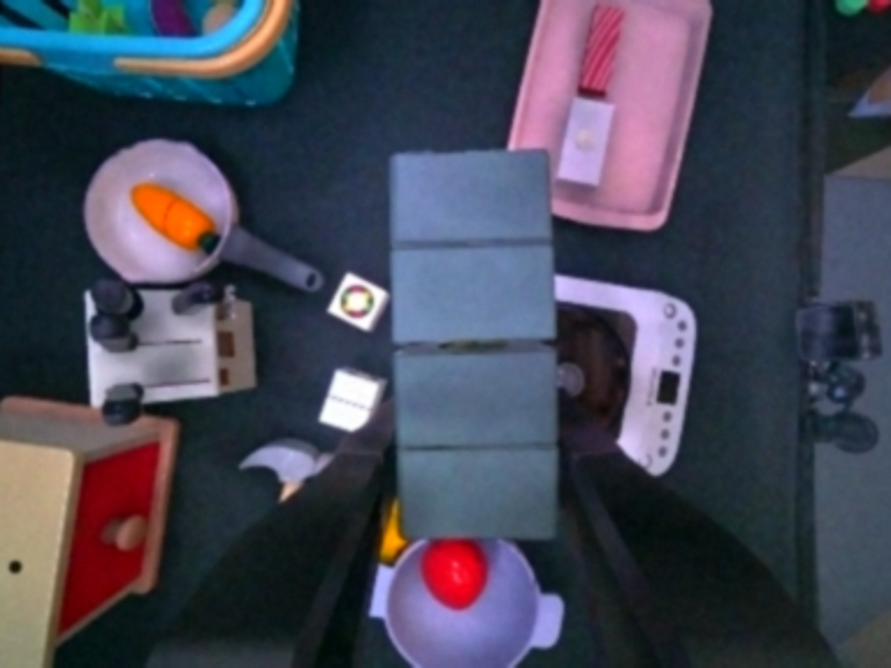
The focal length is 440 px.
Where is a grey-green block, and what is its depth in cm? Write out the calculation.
Pixel: (453, 390)
Opposite edges: (394, 398), (556, 392)
Size in pixels = sqrt((556 - 394)^2 + (398 - 392)^2) = 162 px
Actual size: about 3.6 cm
Distance from the camera = focal length * actual size / size in pixels = 440 * 3.6 / 162 = 9.8 cm
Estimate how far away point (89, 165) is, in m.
0.39
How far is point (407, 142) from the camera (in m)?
0.40
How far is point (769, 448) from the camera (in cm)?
39.5
